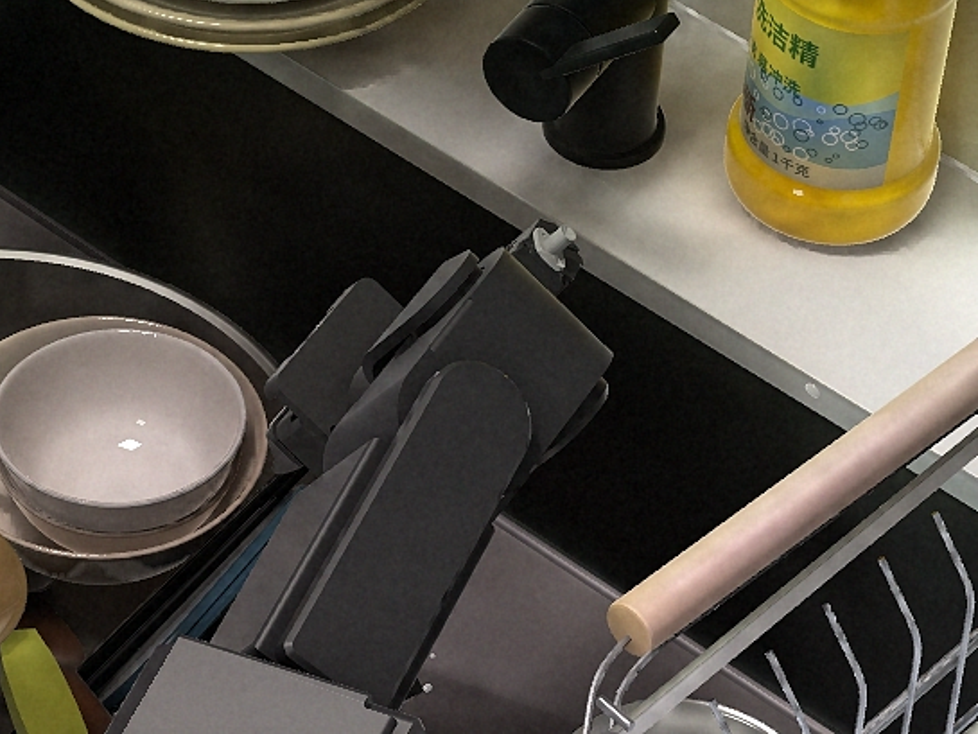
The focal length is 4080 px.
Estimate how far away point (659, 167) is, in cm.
176.4
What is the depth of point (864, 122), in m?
1.679
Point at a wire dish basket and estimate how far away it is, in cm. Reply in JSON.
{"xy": [781, 519], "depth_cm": 135.8}
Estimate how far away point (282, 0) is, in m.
1.753
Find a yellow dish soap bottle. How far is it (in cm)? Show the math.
Position in the image: (844, 131)
Edge pixels: (745, 79), (936, 107)
Apparent span = √((936 − 745)² + (107 − 79)²) = 193 px
Actual span ≈ 8.0 cm
Distance from the camera = focal length × actual span ÷ apparent span = 4080 × 8.0 ÷ 193 = 169.1 cm
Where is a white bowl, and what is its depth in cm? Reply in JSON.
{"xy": [160, 435], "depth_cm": 185.2}
